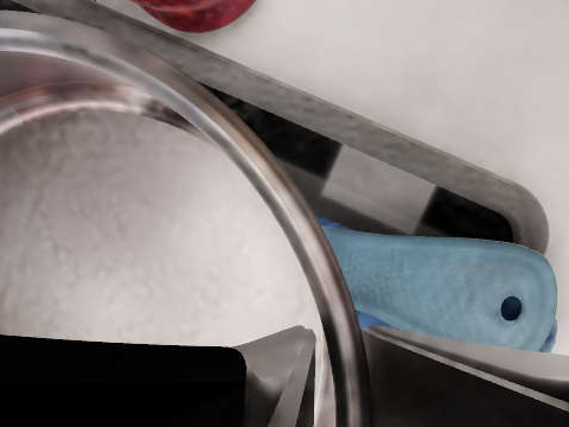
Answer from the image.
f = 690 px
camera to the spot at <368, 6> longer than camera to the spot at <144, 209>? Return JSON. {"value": true}
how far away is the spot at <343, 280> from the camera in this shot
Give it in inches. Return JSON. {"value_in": 3.1}
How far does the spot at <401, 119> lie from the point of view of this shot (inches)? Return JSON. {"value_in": 6.9}
